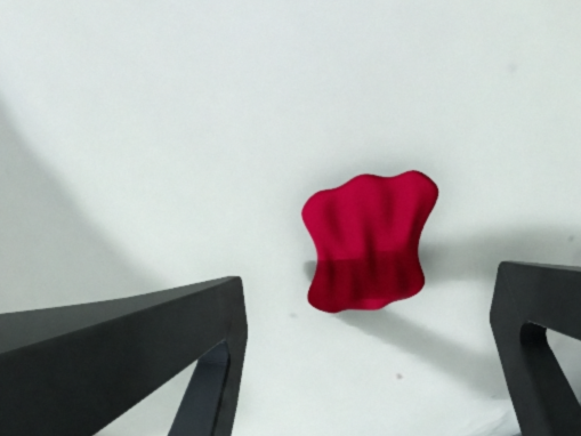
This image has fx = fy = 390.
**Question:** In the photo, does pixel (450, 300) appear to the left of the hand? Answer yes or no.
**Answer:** no

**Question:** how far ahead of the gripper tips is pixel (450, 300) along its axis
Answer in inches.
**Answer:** Roughly 0.7 inches.

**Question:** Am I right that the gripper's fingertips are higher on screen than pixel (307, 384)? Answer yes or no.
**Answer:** Yes.

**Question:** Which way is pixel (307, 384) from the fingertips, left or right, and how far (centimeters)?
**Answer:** About 1.6 centimeters left.

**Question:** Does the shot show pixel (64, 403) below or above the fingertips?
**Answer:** In the shot, pixel (64, 403) is below the fingertips.

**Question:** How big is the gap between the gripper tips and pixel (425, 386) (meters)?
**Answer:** 0.061 meters from the fingertips.

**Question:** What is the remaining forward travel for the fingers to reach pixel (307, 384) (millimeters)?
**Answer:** Around 26 millimeters to go.

